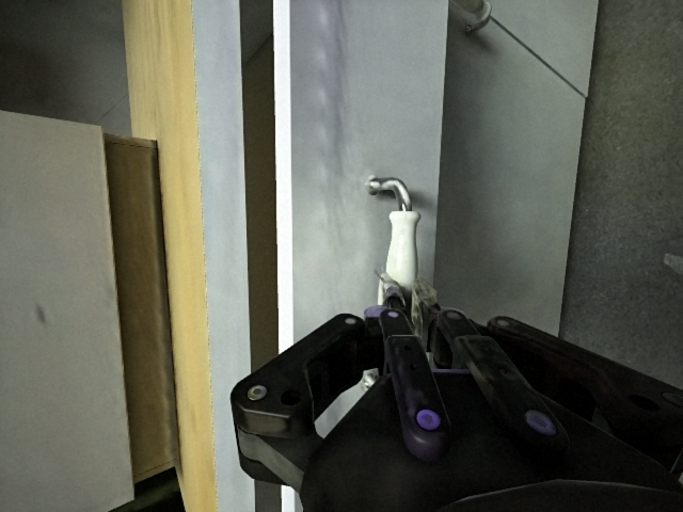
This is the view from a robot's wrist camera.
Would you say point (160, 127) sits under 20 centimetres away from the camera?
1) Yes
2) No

2

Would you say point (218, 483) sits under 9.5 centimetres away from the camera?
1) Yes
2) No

2

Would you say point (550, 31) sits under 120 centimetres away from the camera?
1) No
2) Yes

2

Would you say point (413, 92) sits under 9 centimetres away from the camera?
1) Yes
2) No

2

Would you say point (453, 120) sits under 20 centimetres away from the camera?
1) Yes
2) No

2

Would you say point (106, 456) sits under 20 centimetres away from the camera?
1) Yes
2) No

2

